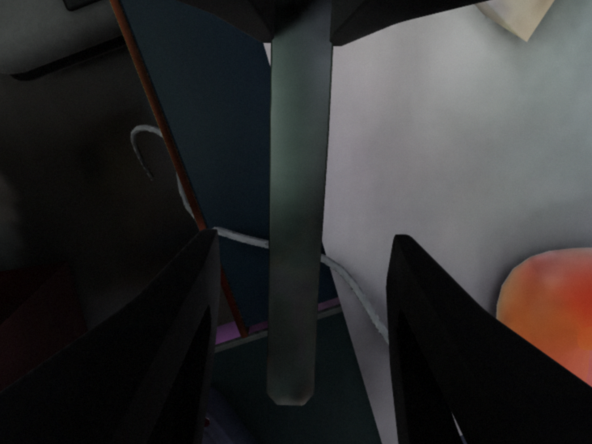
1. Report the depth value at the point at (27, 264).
The distance from the camera to the point at (27, 264) is 100.4 centimeters.
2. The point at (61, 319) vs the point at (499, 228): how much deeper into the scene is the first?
Relative to the camera, the point at (61, 319) is deeper than the point at (499, 228) by 70.3 centimeters.
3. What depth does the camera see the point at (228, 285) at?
The photo places the point at (228, 285) at a depth of 25.1 centimeters.
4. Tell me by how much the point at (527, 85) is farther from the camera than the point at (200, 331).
The front-to-back separation from the point at (200, 331) back to the point at (527, 85) is 11.5 centimeters.
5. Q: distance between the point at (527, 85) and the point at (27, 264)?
The distance from the point at (527, 85) to the point at (27, 264) is 94.3 centimeters.
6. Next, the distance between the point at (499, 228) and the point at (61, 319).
Measured point to point, the point at (499, 228) and the point at (61, 319) are 84.0 centimeters apart.
